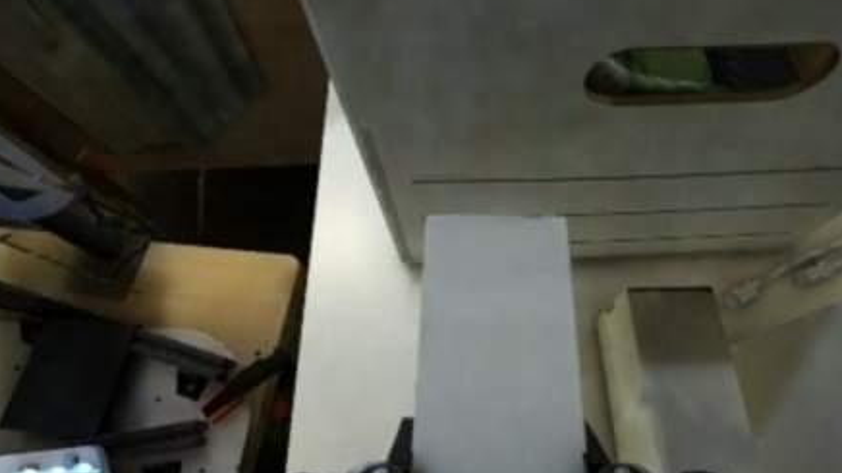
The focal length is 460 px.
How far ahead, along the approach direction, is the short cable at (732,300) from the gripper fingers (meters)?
Approx. 0.161 meters.
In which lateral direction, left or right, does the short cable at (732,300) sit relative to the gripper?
Right.
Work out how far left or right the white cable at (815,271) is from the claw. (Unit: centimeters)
Right: 25.6 centimeters.
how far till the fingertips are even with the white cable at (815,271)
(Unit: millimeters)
Approx. 183 millimeters.
